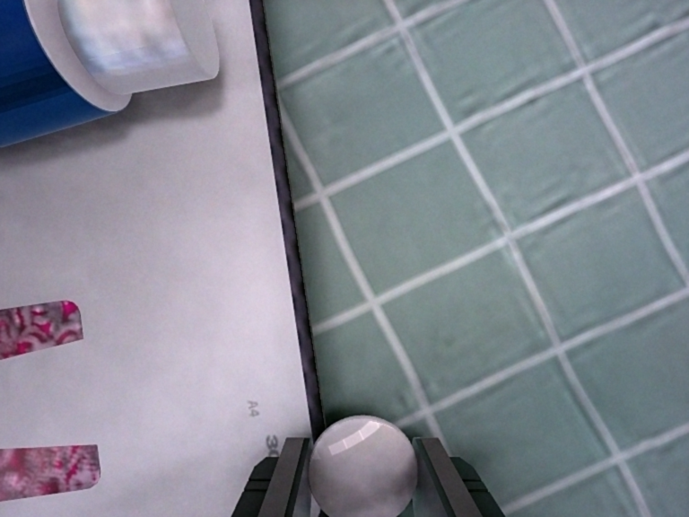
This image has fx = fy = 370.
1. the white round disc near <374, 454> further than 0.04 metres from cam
Yes
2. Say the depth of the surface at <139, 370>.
Approximately 0.11 metres
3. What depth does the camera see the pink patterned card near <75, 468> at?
Approximately 0.11 metres
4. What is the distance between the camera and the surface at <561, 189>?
Approximately 0.12 metres
